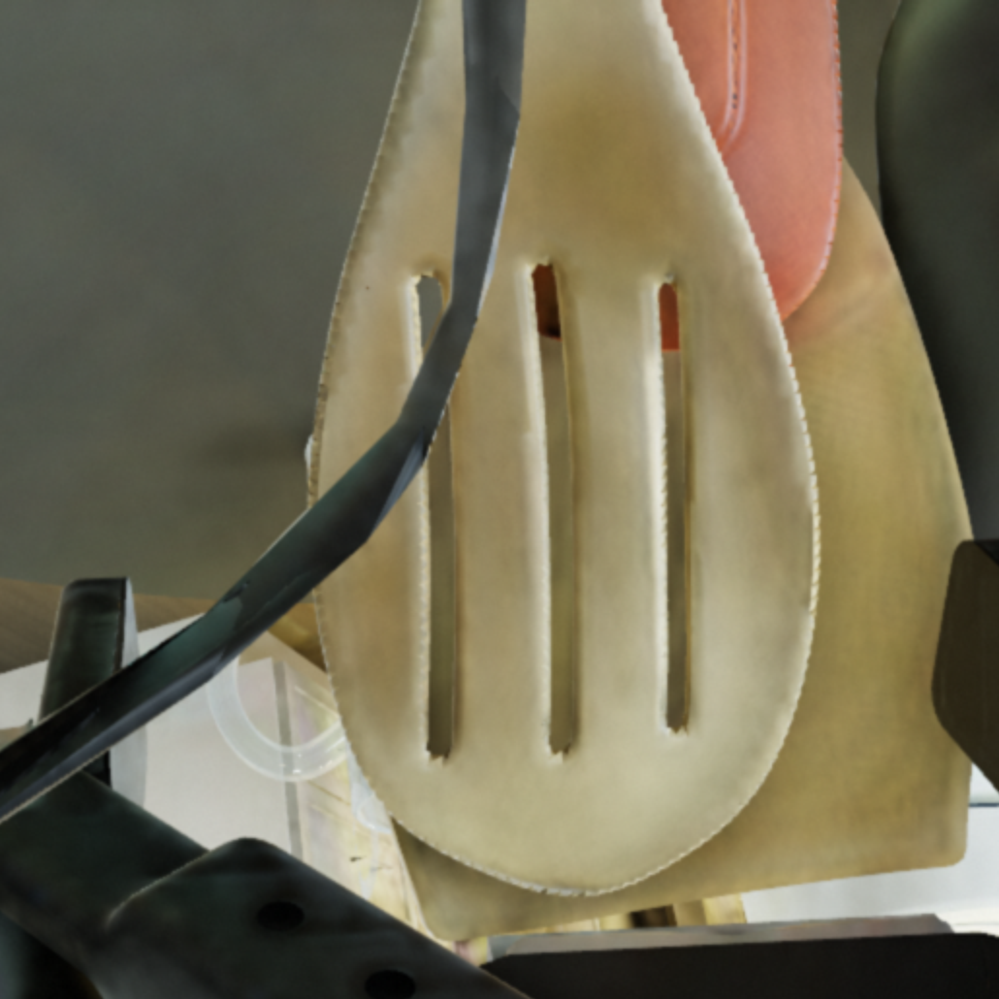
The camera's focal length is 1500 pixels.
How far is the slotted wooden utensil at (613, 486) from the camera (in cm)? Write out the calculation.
Physical span ≈ 8.5 cm
Edge pixels: (475, 868), (727, 173)
Span in pixels = sqrt((727 - 475)^2 + (868 - 173)^2) = 739 px
Distance = focal length * physical span / span in pixels = 1500 * 8.5 / 739 = 17.3 cm
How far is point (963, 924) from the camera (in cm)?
48.1
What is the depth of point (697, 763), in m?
0.179
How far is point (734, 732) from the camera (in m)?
0.179
